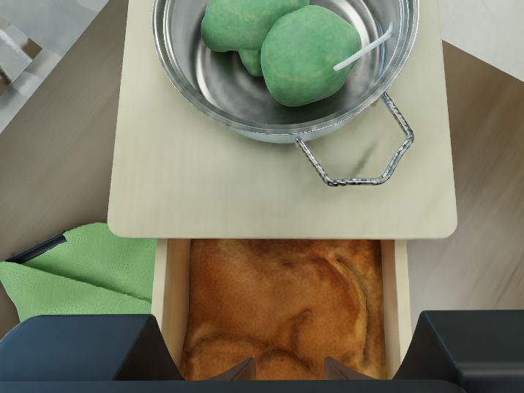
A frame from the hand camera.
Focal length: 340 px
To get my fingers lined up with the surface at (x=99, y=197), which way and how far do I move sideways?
Roughly 14.6 cm to the left.

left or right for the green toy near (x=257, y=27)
Left, judging by the image.

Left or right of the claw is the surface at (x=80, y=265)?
Confirmed: left.

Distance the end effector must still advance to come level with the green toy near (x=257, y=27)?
3.9 cm or so.

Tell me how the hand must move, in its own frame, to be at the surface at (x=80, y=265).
The TCP reaches the surface at (x=80, y=265) after a tool-frame translation of 15.3 cm to the left, 2.3 cm down and 10.2 cm forward.

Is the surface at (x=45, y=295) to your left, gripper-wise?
Yes.

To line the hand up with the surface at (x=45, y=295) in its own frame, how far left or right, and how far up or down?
Shift 16.8 cm to the left and 3.3 cm down.

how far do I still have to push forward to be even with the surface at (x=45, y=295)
8.1 cm or so.

